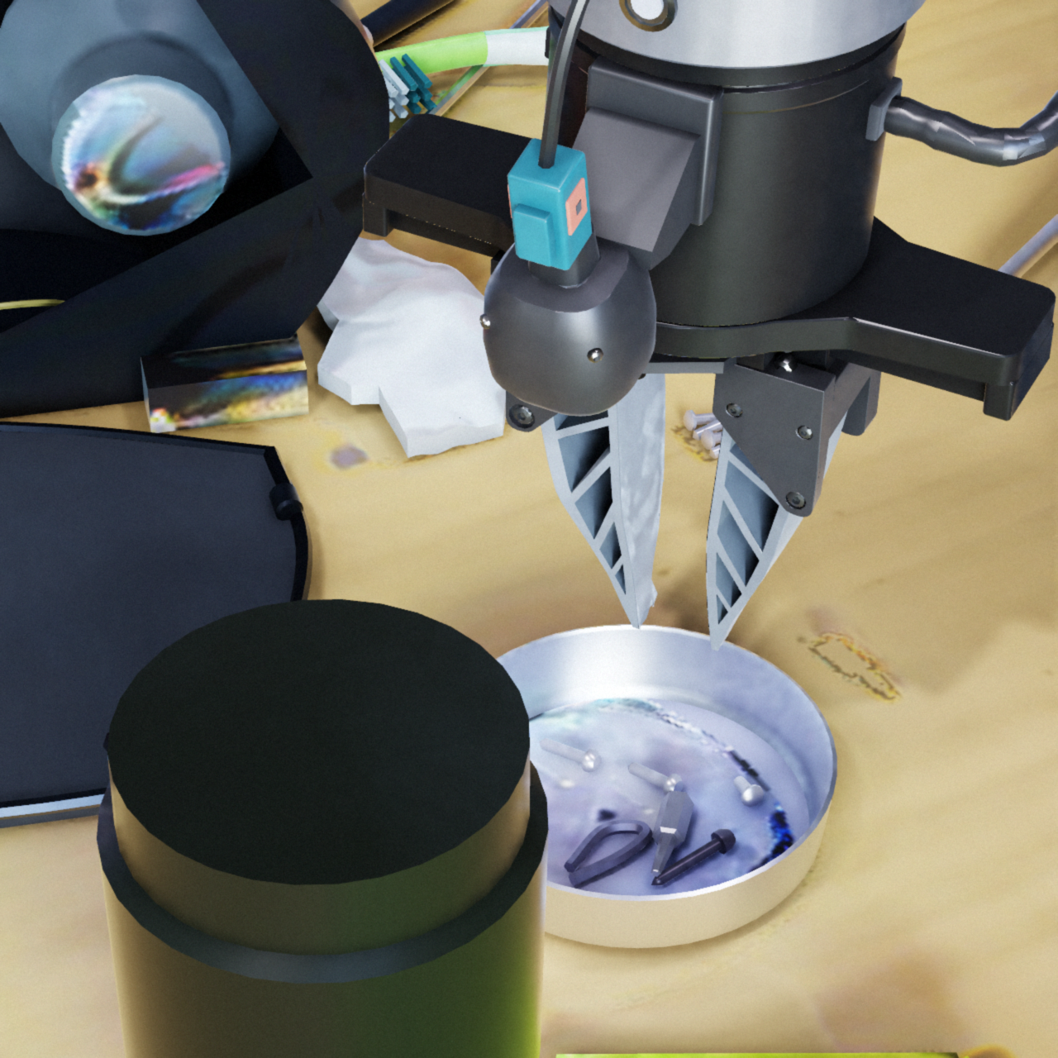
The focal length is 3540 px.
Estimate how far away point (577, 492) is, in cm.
74.7
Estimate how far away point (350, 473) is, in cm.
87.7
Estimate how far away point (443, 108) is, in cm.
99.7
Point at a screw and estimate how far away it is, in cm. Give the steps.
Position in the image: (722, 836)
Endpoints: (656, 885), (733, 834)
Size in pixels = √((733 − 656)² + (885 − 834)²) = 92 px
True size ≈ 2.1 cm
Depth = focal length × true size / size in pixels = 3540 × 2.1 / 92 = 80.8 cm
